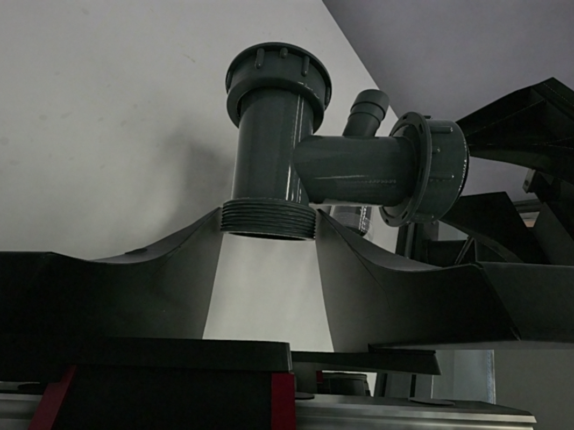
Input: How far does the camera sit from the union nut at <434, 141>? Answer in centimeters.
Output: It's roughly 12.2 centimeters from the lens.
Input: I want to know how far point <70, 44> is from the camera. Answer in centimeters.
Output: Around 14.9 centimeters.
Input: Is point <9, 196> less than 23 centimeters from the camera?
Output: Yes.
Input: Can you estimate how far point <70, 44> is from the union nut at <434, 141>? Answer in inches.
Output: approx 9.7 inches
